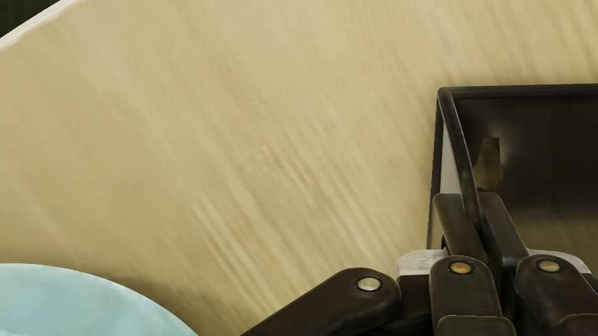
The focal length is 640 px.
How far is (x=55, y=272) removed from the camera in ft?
0.65

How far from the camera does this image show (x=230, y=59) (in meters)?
0.20

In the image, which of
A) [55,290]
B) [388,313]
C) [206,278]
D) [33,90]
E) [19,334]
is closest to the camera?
[388,313]

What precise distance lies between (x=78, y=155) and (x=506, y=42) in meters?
0.14

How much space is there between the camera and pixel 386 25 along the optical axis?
0.19m

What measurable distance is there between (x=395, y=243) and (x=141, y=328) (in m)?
0.09

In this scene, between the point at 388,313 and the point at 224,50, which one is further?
the point at 224,50

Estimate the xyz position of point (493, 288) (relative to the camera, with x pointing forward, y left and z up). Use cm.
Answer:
(11.6, -3.6, -2.2)

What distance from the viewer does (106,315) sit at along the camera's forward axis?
0.18 m

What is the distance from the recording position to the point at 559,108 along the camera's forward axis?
18.6cm

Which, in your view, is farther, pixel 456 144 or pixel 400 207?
pixel 400 207

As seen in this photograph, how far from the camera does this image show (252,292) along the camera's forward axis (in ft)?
0.75

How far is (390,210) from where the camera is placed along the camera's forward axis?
21.5cm

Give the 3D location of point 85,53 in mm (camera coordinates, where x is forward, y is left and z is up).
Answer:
(201, 65, 35)

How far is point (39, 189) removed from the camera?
21.9 centimetres

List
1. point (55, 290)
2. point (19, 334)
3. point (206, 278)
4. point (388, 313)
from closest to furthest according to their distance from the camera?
point (388, 313) < point (19, 334) < point (55, 290) < point (206, 278)

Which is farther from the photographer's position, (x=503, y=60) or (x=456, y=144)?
(x=503, y=60)

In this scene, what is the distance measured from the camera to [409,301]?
123 mm

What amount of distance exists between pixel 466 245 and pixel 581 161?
0.08 meters

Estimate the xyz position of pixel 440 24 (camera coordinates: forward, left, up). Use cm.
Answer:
(19.2, -4.3, 4.4)

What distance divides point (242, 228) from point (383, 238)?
4.9 cm

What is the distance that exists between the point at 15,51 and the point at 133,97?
0.122 ft

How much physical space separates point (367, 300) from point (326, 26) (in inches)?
4.11
